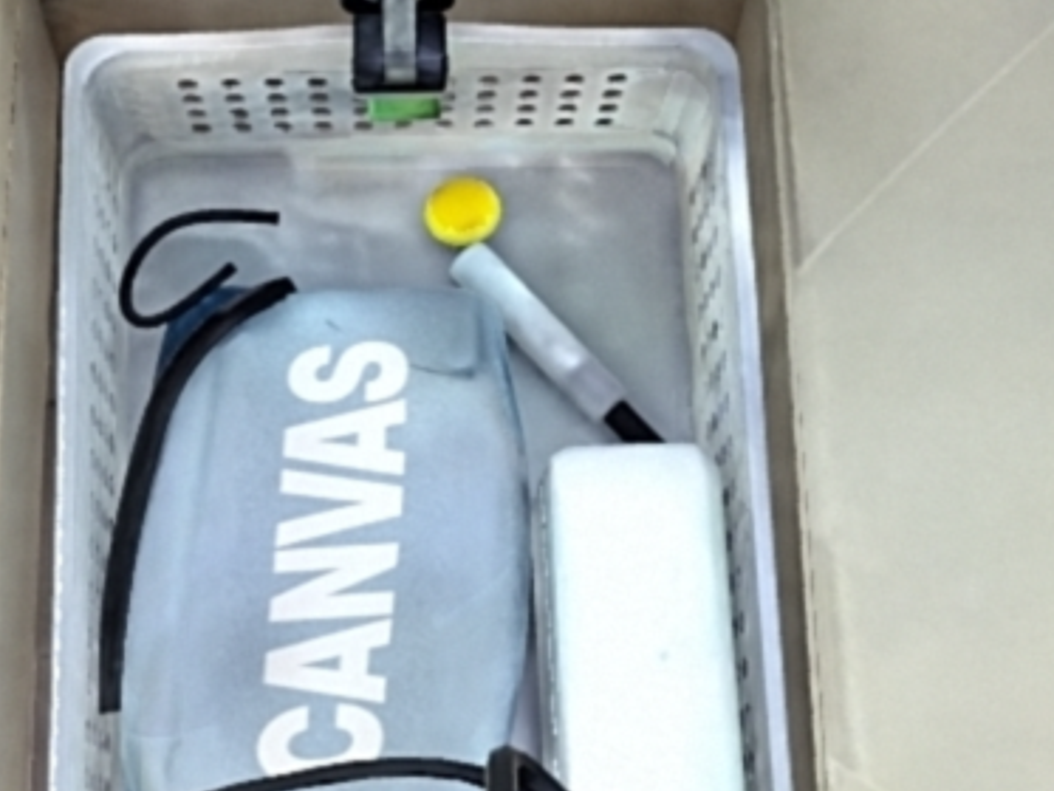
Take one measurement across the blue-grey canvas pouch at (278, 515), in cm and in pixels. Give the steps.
Physical size ≈ 12.7 cm
Edges: (116, 515), (530, 515)
Apparent size = 530 − 116 = 414 px
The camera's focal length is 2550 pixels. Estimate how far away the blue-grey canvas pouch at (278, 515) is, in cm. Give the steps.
Distance from the camera = focal length × physical size ÷ apparent size = 2550 × 12.7 ÷ 414 = 78.2 cm
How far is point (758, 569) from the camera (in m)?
0.753
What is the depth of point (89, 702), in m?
0.754
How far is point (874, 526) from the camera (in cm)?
76.2
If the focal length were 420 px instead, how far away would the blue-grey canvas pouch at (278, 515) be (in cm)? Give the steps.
Distance from the camera = focal length × physical size ÷ apparent size = 420 × 12.7 ÷ 414 = 12.9 cm
